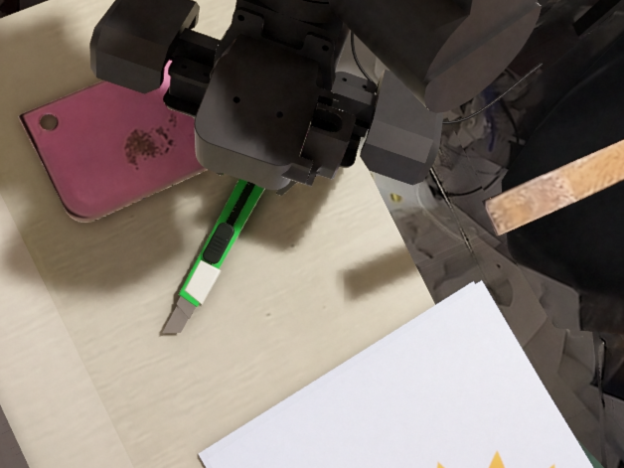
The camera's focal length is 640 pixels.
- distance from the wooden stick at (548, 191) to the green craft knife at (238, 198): 20 centimeters
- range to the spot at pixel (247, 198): 43 centimeters
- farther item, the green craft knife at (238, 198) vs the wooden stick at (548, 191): the green craft knife
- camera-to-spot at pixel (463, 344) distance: 43 centimeters
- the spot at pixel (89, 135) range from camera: 43 centimeters
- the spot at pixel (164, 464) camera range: 41 centimeters
